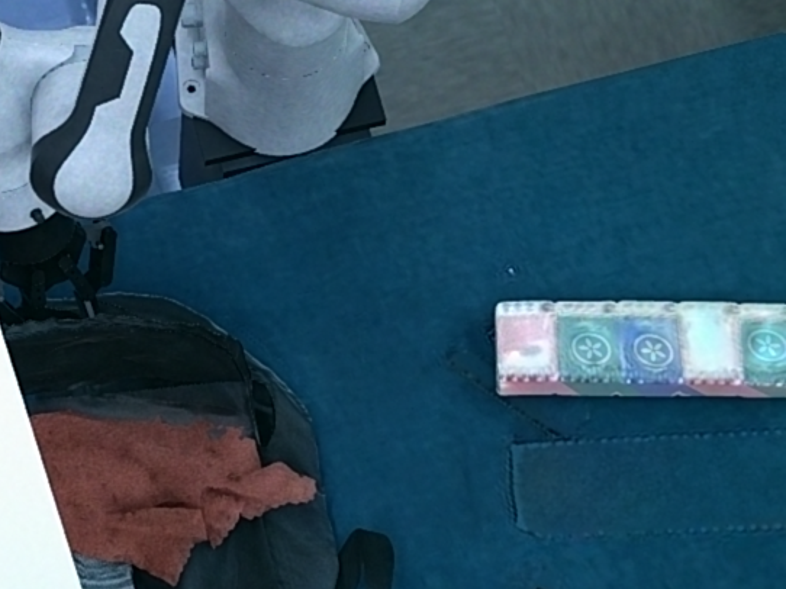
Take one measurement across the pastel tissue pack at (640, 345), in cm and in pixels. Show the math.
True size ≈ 8.4 cm
Opposite edges: (640, 301), (640, 396)
Size in pixels = 396 − 301 = 95 px
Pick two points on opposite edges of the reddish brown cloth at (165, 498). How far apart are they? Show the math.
True size ≈ 13.2 cm
Opposite edges: (156, 577), (175, 426)
Size in pixels = √((175 − 156)² + (577 − 426)²) = 152 px
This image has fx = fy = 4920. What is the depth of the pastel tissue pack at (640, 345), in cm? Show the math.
Depth = focal length × true size ÷ size in pixels = 4920 × 8.4 ÷ 95 = 435.0 cm
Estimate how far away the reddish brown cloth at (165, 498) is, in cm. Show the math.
Depth = focal length × true size ÷ size in pixels = 4920 × 13.2 ÷ 152 = 427.3 cm
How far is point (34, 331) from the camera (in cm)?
420.5
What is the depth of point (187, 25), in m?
4.466
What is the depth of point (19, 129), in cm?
409.2
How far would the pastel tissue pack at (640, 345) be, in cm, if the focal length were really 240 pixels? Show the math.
Depth = focal length × true size ÷ size in pixels = 240 × 8.4 ÷ 95 = 21.2 cm
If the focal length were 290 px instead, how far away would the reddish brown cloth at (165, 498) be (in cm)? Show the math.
Depth = focal length × true size ÷ size in pixels = 290 × 13.2 ÷ 152 = 25.2 cm
